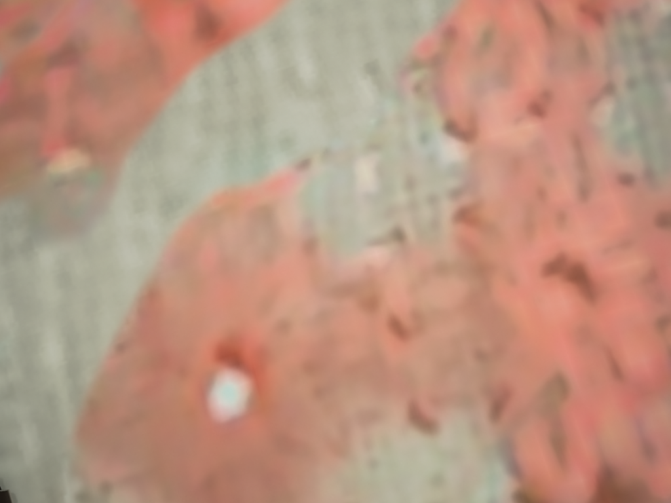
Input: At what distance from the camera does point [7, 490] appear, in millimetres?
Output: It's 90 millimetres away.
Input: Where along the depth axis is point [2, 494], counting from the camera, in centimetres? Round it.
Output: Roughly 9 centimetres.
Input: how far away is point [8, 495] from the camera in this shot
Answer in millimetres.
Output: 89 millimetres.
